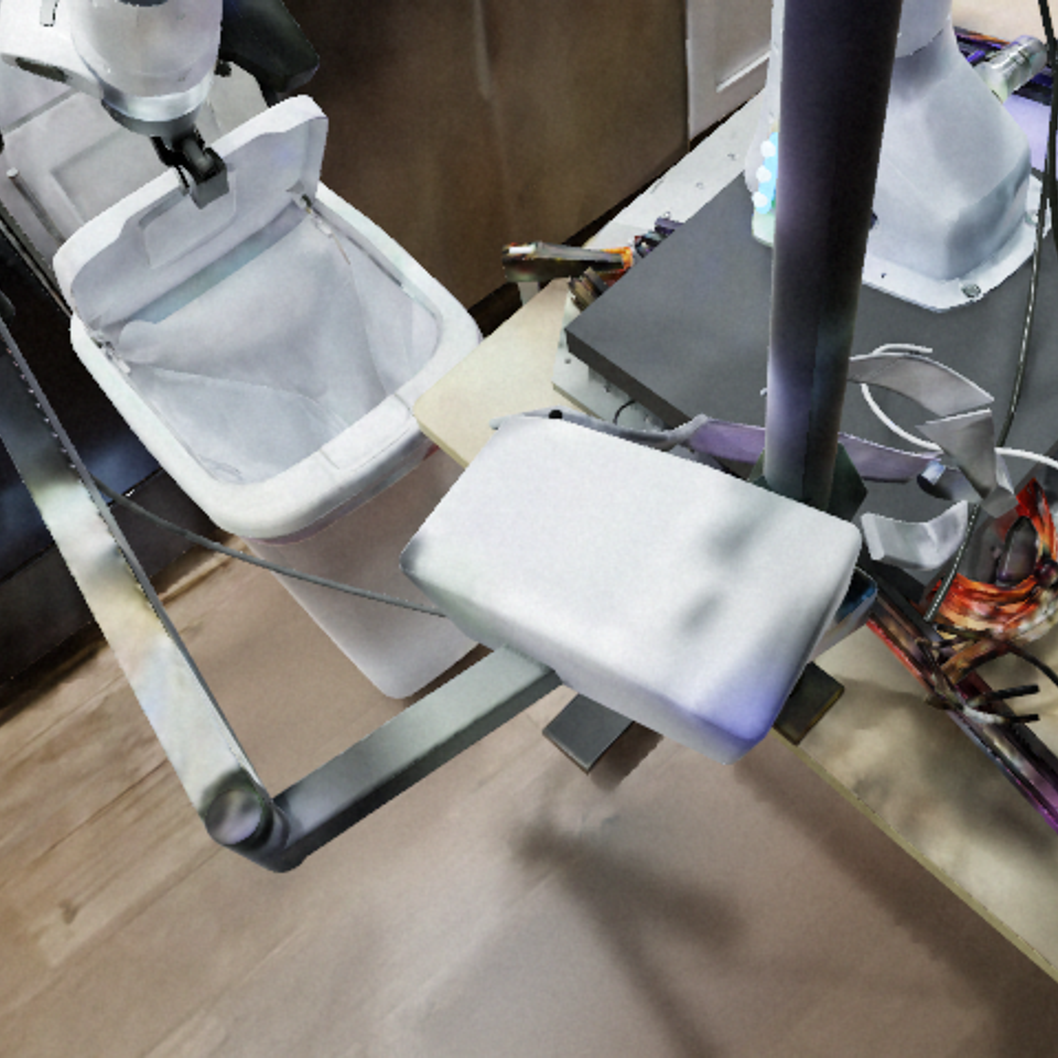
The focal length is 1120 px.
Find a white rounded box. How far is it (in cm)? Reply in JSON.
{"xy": [706, 571], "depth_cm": 40.5}
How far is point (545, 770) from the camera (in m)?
1.447
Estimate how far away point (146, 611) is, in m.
0.452
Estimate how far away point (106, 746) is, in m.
1.529
